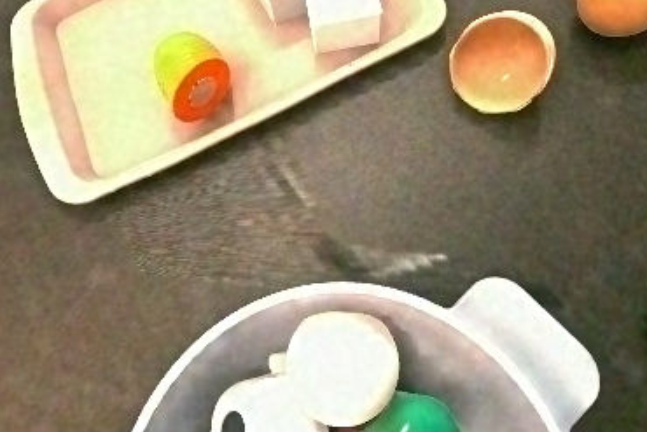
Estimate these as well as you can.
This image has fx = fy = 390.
> Teleop here, how wide is the white toy egg at column 340, row 368 so I can set the jaws?
The physical width of the white toy egg at column 340, row 368 comes out to 3.5 cm.
